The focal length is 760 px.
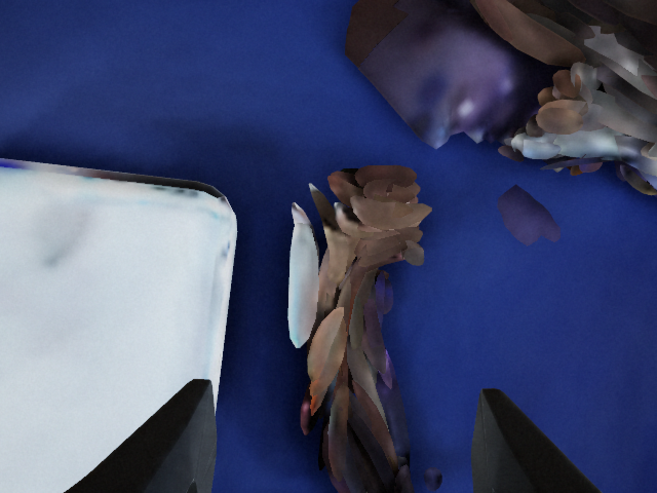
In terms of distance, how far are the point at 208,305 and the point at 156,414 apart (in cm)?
6.4

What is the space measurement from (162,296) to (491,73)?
0.091 m

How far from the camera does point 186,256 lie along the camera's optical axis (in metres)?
0.160

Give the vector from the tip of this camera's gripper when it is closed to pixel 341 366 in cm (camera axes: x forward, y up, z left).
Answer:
(5.8, -0.2, 0.0)

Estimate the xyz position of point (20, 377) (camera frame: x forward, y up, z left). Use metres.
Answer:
(0.156, -0.026, 0.062)

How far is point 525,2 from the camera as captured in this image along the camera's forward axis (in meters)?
0.182

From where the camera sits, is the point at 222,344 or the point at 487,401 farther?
the point at 222,344

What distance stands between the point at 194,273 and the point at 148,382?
24 millimetres

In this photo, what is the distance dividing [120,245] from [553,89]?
0.103m

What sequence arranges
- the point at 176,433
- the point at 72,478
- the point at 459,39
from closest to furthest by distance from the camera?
the point at 176,433, the point at 72,478, the point at 459,39

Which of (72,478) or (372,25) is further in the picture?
(372,25)

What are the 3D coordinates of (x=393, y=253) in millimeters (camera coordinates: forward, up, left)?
(173, -2, -15)

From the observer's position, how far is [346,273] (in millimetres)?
179

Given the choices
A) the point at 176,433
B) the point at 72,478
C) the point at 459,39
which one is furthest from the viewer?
the point at 459,39

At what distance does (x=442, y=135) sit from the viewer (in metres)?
0.194

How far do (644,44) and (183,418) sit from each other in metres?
0.138

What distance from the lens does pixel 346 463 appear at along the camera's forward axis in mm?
172

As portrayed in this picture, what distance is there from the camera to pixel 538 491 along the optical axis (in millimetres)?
81

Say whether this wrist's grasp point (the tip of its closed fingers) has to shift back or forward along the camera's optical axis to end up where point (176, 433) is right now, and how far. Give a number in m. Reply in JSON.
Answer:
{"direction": "back", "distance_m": 0.024}

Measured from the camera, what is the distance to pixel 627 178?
193 millimetres

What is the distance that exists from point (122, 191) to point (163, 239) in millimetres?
13

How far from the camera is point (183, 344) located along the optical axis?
0.159 metres

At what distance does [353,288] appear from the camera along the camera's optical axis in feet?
0.570

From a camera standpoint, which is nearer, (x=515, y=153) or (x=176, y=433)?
(x=176, y=433)

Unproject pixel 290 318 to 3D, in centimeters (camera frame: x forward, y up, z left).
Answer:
(16.2, -1.5, 0.8)

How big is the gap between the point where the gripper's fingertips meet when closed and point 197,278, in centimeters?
5.6

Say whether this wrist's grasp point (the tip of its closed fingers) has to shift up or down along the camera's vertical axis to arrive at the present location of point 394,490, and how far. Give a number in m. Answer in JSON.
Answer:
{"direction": "down", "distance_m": 0.031}
